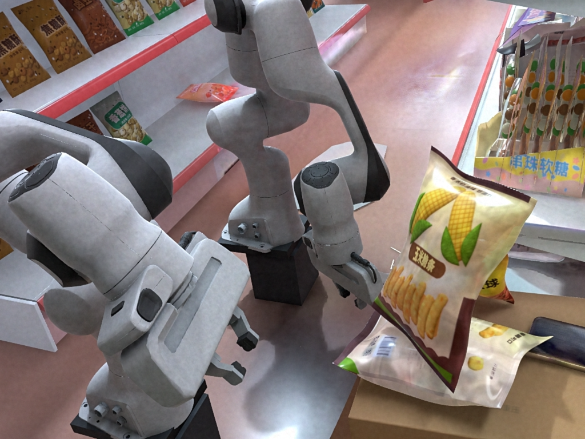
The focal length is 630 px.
From the viewpoint of this photo, the cream corn snack bag seen at 418,288 is 73.5 cm away.
Of point 478,364 and point 45,180, the shallower in depth is point 45,180.
Seen from the camera, of point 136,357 and point 21,66 the further one is point 21,66.
Comparing point 302,111 and point 53,62, the more distant object is point 53,62.
